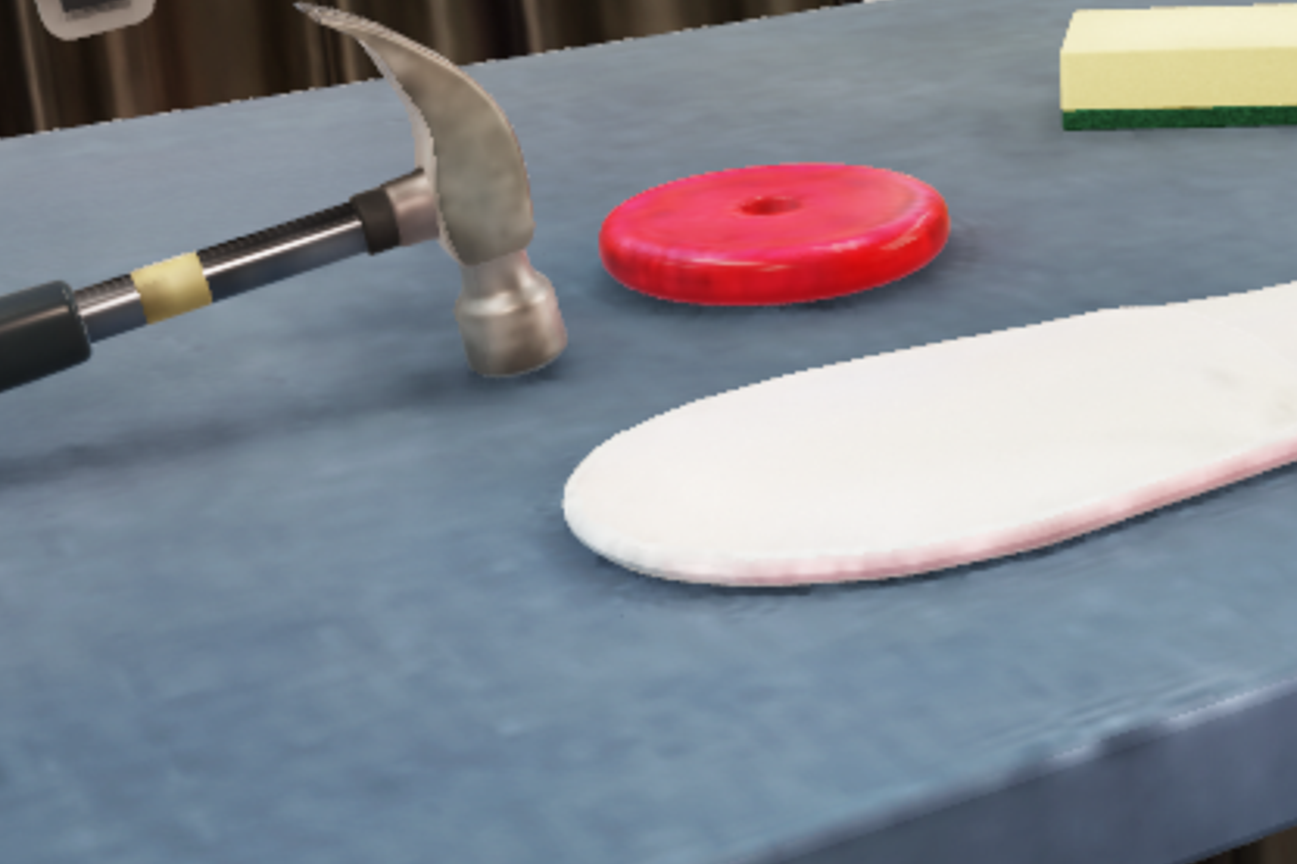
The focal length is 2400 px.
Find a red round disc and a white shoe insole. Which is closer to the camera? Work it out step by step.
Red round disc: at (796, 244), depth ≈ 62.1 cm
White shoe insole: at (964, 441), depth ≈ 48.9 cm
Compare the depths: 48.9 < 62.1
Answer: white shoe insole
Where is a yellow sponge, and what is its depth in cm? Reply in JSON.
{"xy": [1142, 70], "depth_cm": 77.4}
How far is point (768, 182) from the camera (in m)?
0.683
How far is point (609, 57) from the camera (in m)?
0.939
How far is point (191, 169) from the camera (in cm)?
80.2
